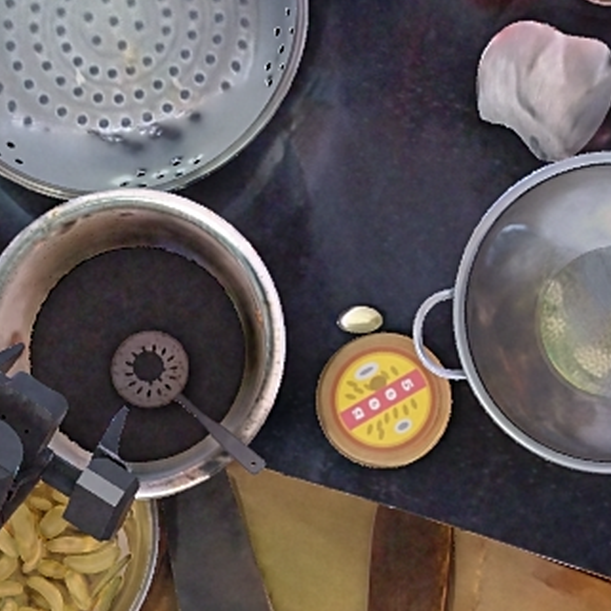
What distance is the perforated steel basin at 139,8 from the camera at?
A) 7.85 metres
B) 4.56 metres
=> B) 4.56 metres
From this vantage point, how far off is the spot at pixel 307,10?
A) 4.51 metres
B) 7.92 metres
C) 2.57 metres
=> A) 4.51 metres
Give me the range from the camera to the spot at pixel 610,118.
A) 2.57 metres
B) 4.53 metres
=> B) 4.53 metres
Camera-to-spot at pixel 368,267 range?
A) 6.97 metres
B) 4.53 metres
=> B) 4.53 metres
Camera distance of the spot at pixel 541,318?
A) 4.50 metres
B) 7.76 metres
C) 23.02 metres
D) 13.36 metres
=> A) 4.50 metres
How long would a straight line from the perforated steel basin at 139,8 to the spot at pixel 541,318 be?
A) 0.19 metres
B) 0.41 metres
=> B) 0.41 metres
